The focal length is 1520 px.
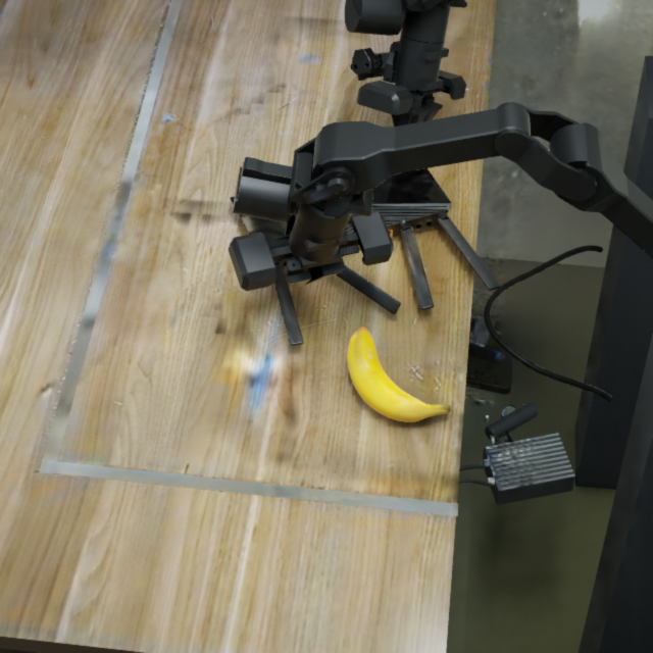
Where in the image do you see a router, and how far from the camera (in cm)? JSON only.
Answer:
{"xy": [420, 204], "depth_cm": 195.3}

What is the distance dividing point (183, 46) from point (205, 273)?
0.466 metres

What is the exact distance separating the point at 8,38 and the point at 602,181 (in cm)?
103.7

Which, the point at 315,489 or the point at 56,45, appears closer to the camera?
the point at 315,489

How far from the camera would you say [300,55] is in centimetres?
221.3

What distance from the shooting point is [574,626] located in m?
2.571

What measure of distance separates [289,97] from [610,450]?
935 millimetres

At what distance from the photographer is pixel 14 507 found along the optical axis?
168.0cm

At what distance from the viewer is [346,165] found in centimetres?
159.8

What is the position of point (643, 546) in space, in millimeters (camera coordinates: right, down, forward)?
(420, 292, 2020)

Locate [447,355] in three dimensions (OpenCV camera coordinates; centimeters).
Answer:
(14.5, 3.5, 182.6)

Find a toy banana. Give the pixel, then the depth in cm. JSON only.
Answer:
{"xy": [407, 405], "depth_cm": 173.1}

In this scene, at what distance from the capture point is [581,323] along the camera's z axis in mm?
3032

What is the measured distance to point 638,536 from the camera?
2004mm

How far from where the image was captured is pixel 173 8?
2290 mm

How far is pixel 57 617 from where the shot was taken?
1.586 meters

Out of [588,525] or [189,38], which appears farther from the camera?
[588,525]

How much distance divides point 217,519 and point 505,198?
4.974 ft
